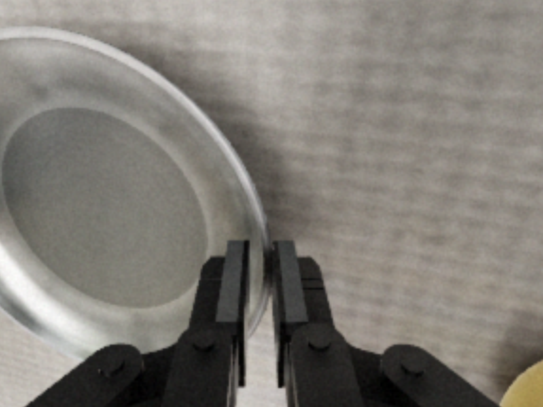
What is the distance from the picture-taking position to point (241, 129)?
0.458 ft

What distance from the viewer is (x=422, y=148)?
0.422ft

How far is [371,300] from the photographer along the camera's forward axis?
0.526 feet

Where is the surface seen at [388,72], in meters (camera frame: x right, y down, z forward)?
(0.034, -0.039, 0.120)

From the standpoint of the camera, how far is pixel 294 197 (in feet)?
0.483

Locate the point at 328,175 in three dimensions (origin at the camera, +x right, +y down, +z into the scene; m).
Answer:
(0.019, -0.010, 0.140)

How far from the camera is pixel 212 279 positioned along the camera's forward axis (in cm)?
11.6

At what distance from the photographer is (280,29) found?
0.121 metres

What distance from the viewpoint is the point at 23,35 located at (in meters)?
0.110

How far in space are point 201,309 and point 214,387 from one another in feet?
0.090

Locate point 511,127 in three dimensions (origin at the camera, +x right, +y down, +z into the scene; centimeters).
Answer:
(6.9, -2.2, 12.0)

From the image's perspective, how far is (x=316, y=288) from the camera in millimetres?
114

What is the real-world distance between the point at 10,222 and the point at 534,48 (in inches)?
7.56

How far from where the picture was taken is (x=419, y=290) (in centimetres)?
15.3
